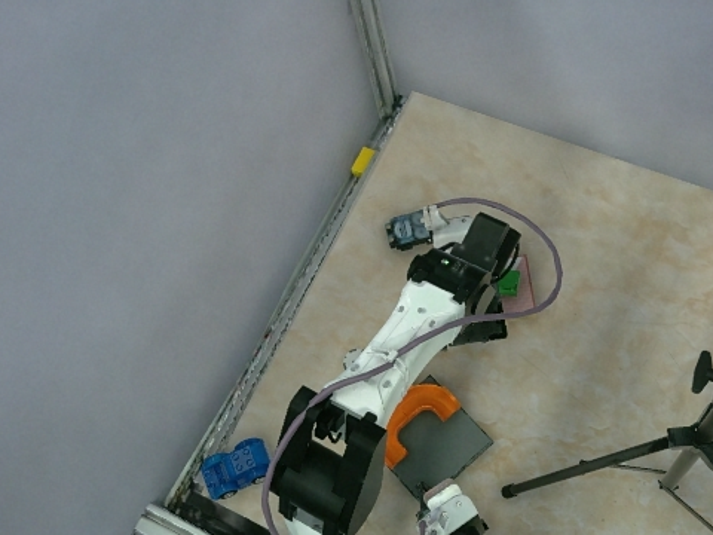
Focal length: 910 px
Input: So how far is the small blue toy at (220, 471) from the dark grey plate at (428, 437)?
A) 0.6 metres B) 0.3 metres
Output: B) 0.3 metres
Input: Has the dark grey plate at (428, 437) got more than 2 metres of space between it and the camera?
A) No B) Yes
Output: A) No
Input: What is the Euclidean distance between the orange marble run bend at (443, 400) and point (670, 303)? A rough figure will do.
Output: 0.3 metres
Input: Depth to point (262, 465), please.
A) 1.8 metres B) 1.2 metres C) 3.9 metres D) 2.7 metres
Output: B) 1.2 metres
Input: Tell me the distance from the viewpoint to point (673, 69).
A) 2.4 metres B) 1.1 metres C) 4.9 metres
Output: B) 1.1 metres
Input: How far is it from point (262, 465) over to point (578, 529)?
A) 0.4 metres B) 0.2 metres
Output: A) 0.4 metres
